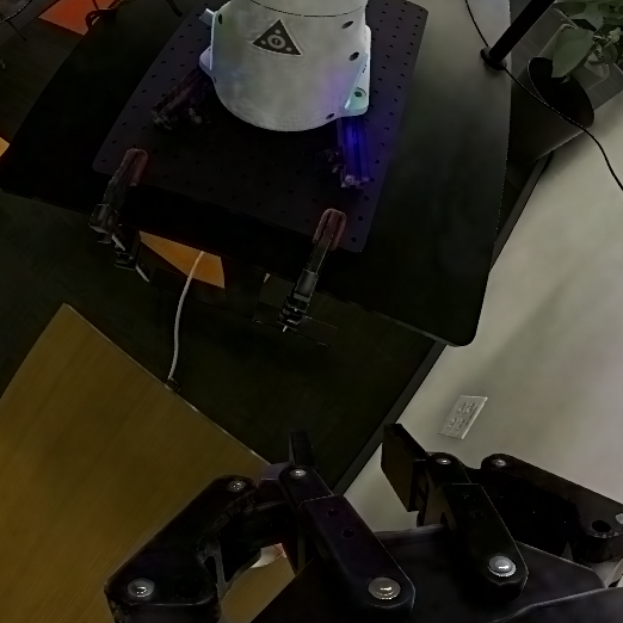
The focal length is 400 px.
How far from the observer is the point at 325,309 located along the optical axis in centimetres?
136.1

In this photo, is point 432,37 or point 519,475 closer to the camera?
point 519,475

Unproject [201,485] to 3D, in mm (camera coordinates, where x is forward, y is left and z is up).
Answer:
(516, 155, -243)

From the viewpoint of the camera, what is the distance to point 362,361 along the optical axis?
4.449ft

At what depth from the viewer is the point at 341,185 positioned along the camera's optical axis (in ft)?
1.346

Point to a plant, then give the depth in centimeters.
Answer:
(573, 42), 106.7 centimeters

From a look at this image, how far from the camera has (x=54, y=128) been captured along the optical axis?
0.383 m

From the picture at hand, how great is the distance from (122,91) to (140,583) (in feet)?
1.675

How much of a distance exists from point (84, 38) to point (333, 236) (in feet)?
1.484

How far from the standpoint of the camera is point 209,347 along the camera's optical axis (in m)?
1.270

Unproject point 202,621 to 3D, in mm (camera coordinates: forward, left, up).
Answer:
(58, 20, -58)

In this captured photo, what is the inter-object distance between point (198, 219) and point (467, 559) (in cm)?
38.5

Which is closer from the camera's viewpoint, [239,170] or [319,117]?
[319,117]

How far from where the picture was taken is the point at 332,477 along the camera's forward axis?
1.272 metres

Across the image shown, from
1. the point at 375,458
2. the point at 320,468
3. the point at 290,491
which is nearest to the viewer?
the point at 290,491

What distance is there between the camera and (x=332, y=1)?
0.766ft

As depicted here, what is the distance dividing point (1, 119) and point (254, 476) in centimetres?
180.9

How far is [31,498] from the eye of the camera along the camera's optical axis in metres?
0.458
